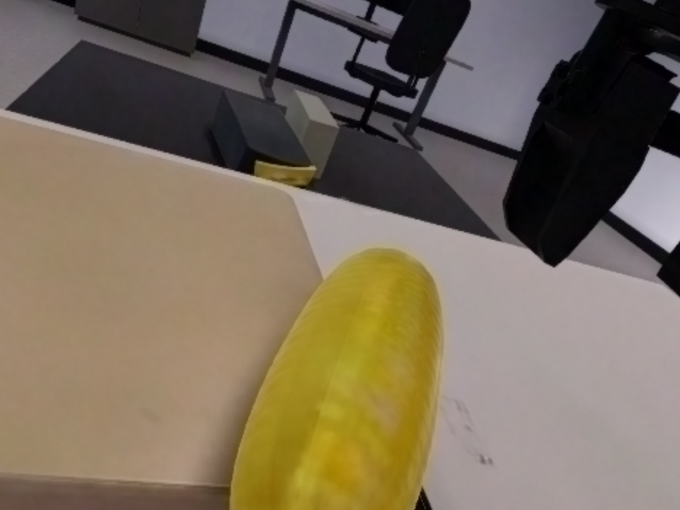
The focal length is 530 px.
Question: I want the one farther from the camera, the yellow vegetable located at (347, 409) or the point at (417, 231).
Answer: the point at (417, 231)

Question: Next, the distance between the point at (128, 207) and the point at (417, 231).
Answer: 430 mm

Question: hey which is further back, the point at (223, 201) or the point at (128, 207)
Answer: the point at (223, 201)

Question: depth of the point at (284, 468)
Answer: 67 mm

